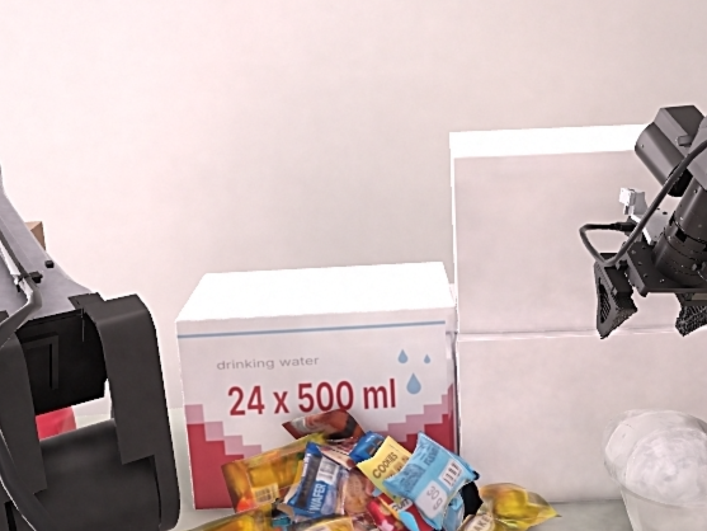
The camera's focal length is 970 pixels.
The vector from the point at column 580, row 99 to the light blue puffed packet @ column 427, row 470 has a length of 1.65 metres.
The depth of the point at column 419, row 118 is 2.50 metres.
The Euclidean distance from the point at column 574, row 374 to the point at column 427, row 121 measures 1.42 metres.
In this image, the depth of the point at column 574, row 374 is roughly 1.18 metres.
